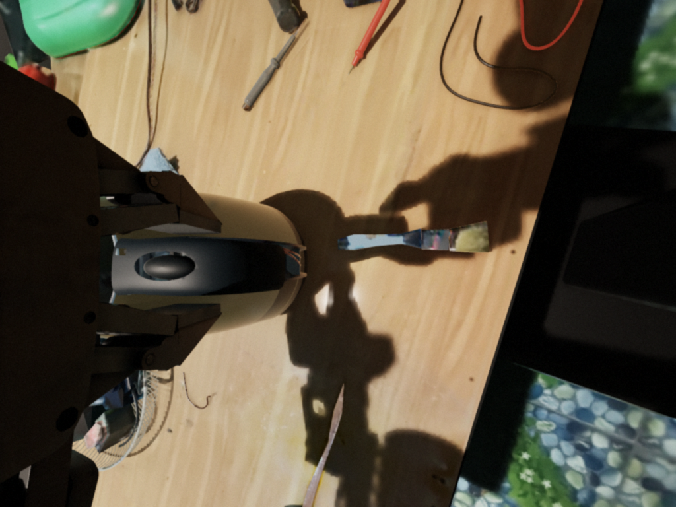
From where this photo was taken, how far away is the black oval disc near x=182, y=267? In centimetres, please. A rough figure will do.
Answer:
The camera is 14 centimetres from the black oval disc near x=182, y=267.
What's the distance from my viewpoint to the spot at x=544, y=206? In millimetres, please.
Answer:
I'd say 609 millimetres.
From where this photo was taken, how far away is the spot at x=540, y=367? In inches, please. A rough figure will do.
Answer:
I'd say 24 inches.
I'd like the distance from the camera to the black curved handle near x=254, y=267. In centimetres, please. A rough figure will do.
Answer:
The black curved handle near x=254, y=267 sits about 16 centimetres away.
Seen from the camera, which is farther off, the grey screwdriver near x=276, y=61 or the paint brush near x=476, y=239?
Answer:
Probably the grey screwdriver.
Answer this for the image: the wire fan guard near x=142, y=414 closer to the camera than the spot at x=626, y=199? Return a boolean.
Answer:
true
